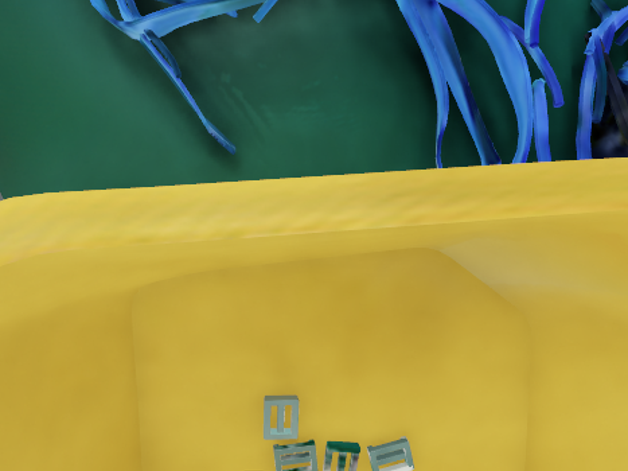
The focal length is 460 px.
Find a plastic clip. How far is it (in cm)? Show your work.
Location: (285, 433)
Endpoints: (281, 395), (281, 440)
Span in pixels = 440 - 395 = 45 px
Real span ~ 2.1 cm
Depth = focal length * real span / span in pixels = 460 * 2.1 / 45 = 21.5 cm
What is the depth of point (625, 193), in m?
0.096
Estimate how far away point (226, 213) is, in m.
0.088
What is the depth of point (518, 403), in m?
0.226
